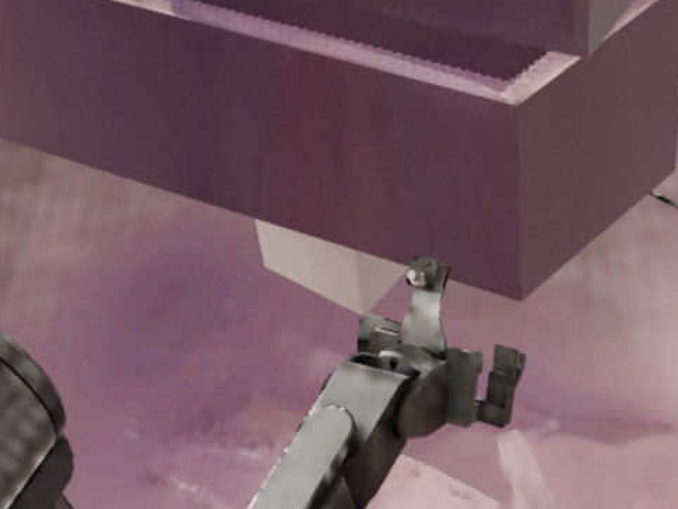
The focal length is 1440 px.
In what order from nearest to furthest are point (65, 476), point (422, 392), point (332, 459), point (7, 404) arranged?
point (7, 404)
point (65, 476)
point (332, 459)
point (422, 392)

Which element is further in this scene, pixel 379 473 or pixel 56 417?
pixel 379 473

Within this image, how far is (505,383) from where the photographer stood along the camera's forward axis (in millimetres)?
1193

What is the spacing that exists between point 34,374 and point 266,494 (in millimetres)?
385

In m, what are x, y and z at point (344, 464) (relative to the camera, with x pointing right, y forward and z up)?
(0.004, 1.072, -0.156)

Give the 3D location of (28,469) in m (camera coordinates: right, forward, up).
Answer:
(-0.151, 0.709, -0.104)

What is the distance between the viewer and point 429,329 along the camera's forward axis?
1.191 m

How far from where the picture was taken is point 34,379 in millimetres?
696

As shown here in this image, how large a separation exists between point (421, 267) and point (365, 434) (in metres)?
0.162

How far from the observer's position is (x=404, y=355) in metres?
1.157

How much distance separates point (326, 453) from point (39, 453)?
379 millimetres

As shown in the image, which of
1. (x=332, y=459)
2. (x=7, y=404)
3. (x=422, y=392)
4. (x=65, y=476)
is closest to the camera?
(x=7, y=404)

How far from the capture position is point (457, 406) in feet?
3.918

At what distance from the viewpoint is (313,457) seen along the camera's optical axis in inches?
41.90

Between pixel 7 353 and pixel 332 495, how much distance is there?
1.355 feet

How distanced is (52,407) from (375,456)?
16.99 inches

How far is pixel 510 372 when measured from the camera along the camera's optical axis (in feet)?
3.921

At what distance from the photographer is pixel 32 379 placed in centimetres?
69.5

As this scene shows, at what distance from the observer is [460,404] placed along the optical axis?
1.193 m

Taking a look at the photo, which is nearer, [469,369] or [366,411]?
[366,411]

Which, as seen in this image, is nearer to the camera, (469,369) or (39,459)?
(39,459)

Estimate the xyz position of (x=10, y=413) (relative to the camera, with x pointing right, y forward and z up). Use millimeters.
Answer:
(-154, 685, -75)
